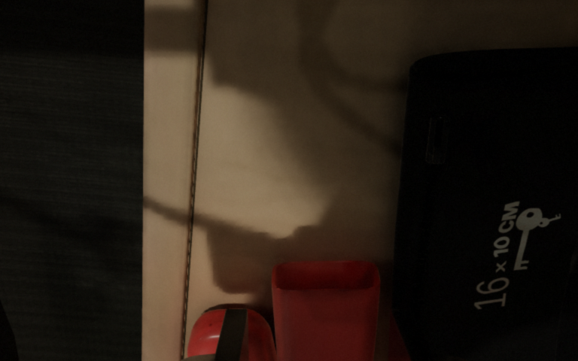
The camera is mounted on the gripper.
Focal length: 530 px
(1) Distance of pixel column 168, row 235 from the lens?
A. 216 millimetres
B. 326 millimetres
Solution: A
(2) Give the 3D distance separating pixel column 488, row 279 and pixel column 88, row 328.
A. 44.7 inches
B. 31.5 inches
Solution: A
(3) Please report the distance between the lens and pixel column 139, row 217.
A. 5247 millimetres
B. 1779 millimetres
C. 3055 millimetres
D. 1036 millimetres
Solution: D
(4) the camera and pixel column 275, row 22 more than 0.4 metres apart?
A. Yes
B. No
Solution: B
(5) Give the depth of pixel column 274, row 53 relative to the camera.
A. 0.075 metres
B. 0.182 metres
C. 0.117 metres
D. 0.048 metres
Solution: B
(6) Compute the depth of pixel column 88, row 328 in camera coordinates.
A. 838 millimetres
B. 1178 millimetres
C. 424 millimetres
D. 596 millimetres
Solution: B
